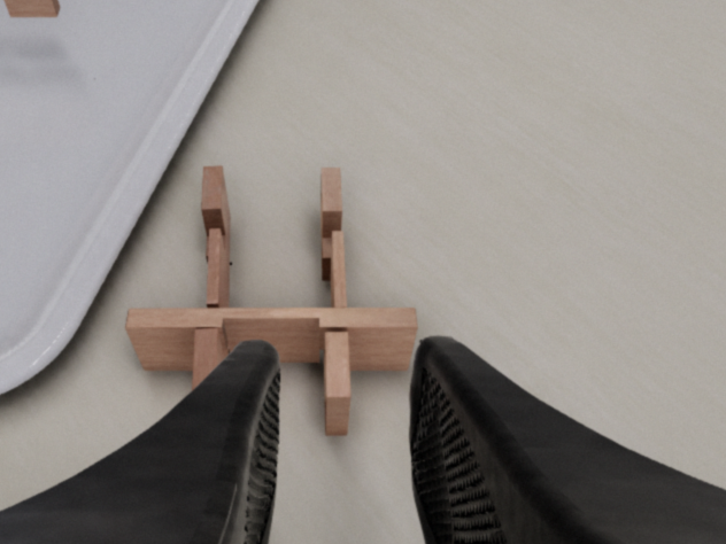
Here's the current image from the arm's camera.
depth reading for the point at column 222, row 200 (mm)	196
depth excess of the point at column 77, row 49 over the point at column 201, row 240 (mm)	45
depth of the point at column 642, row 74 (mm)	274
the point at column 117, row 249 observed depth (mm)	198
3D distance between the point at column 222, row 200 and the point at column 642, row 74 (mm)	179
